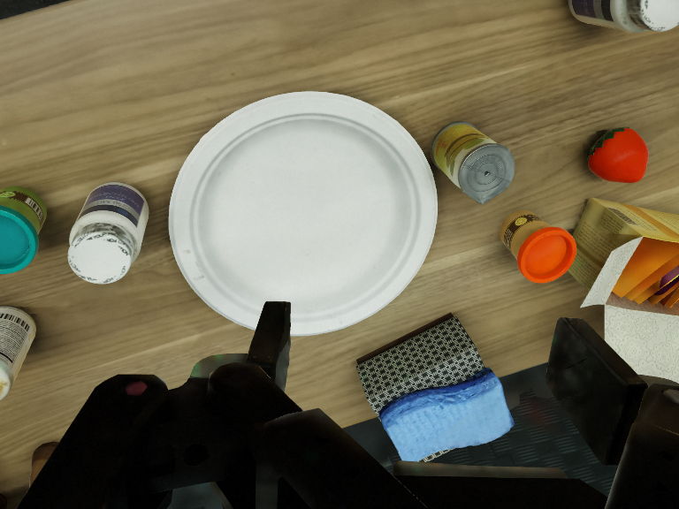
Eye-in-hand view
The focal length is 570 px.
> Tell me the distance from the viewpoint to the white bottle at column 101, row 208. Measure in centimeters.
38.8 cm
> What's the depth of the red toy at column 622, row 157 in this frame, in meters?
0.464 m
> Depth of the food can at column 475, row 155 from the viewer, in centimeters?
41.0 cm
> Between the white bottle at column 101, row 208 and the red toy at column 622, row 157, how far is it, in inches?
15.9 in
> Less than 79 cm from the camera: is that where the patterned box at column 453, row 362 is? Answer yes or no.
yes
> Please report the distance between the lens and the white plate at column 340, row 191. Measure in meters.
0.472 m
